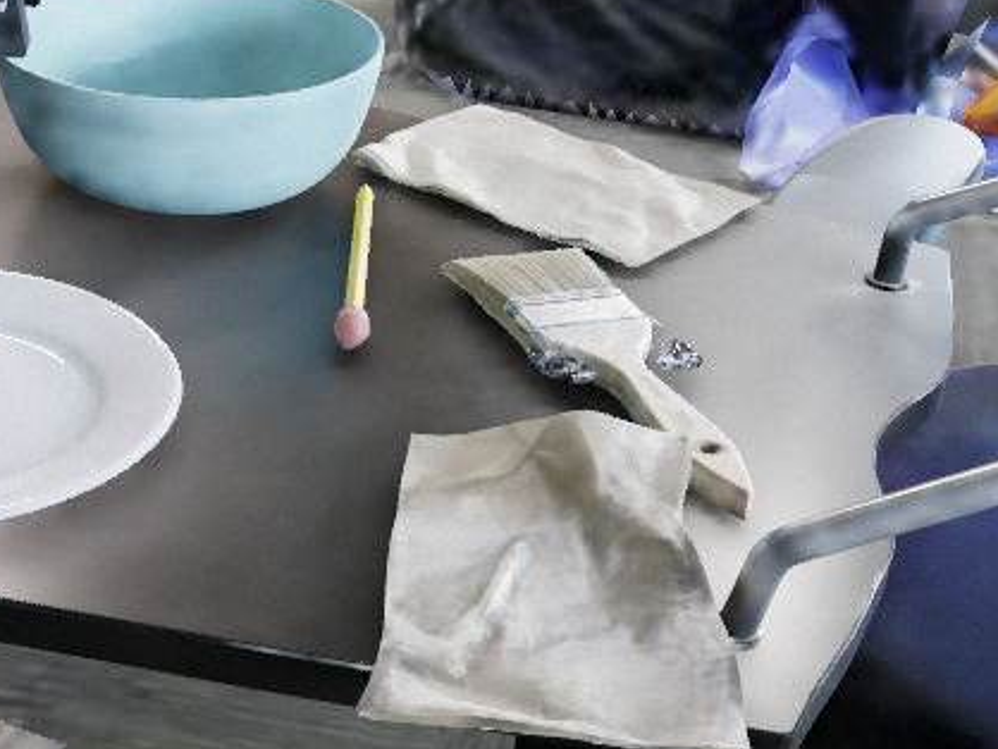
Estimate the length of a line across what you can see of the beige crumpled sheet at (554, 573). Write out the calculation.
True size ≈ 10.1 cm
Edges: (389, 554), (711, 591)
Apparent size = sqrt((711 - 389)^2 + (591 - 554)^2) = 324 px
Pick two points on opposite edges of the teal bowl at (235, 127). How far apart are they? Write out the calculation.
True size ≈ 15.5 cm
Edges: (2, 95), (371, 95)
Apparent size = 371 - 2 = 369 px
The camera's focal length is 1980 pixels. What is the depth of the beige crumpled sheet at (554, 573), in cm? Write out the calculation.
Distance from the camera = focal length * true size / apparent size = 1980 * 10.1 / 324 = 61.7 cm
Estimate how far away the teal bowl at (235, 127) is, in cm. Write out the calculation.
Distance from the camera = focal length * true size / apparent size = 1980 * 15.5 / 369 = 83.2 cm
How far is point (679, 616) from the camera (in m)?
0.60
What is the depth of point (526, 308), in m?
0.77
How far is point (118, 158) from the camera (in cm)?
81.3
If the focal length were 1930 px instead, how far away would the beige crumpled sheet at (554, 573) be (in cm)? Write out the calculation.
Distance from the camera = focal length * true size / apparent size = 1930 * 10.1 / 324 = 60.2 cm
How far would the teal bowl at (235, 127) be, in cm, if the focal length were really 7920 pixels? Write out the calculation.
Distance from the camera = focal length * true size / apparent size = 7920 * 15.5 / 369 = 332.7 cm
